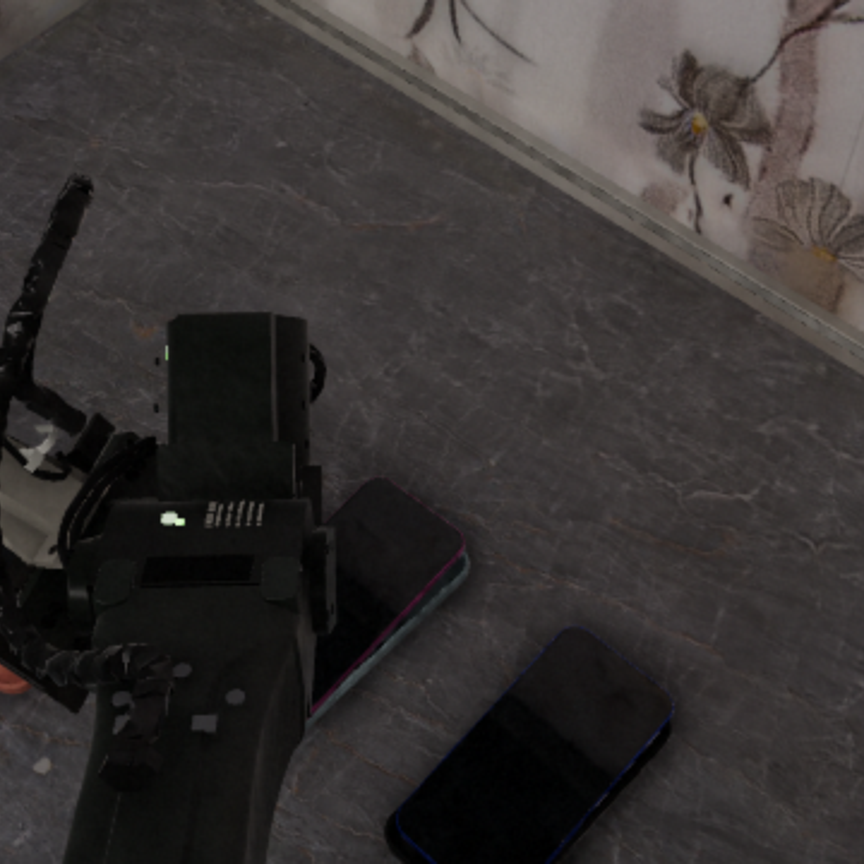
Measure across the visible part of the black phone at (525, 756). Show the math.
Real size: about 7.1 cm
Opposite edges: (482, 717), (590, 815)
Apparent size = sqrt((590 - 482)^2 + (815 - 717)^2) = 146 px
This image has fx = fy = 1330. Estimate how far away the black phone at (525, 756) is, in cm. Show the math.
Depth = focal length * real size / apparent size = 1330 * 7.1 / 146 = 64.7 cm
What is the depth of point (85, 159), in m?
0.953
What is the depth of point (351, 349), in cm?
84.5
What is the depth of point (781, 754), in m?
0.685
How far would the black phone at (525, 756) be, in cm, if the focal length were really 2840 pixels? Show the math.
Depth = focal length * real size / apparent size = 2840 * 7.1 / 146 = 138.1 cm
